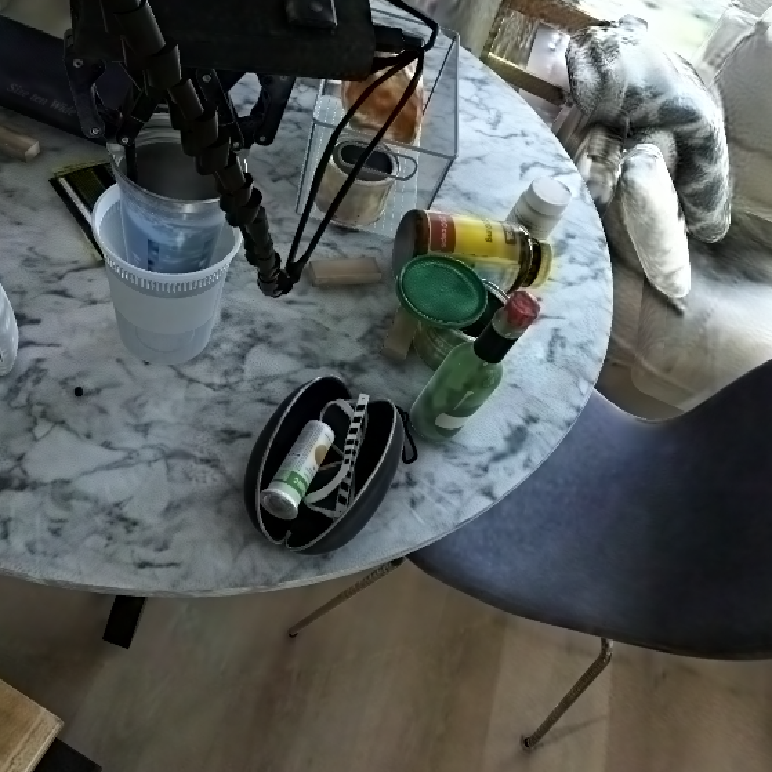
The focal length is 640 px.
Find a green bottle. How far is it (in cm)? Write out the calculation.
Pixel: (478, 370)
Opposite edges: (446, 357), (490, 395)
Apparent size = √((490 − 446)² + (395 − 357)²) = 58 px
Real size ≈ 4.8 cm
Depth = focal length × real size / apparent size = 640 × 4.8 / 58 = 53.0 cm
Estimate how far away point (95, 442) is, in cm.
53.7
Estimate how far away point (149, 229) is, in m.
0.467
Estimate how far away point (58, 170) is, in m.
0.701
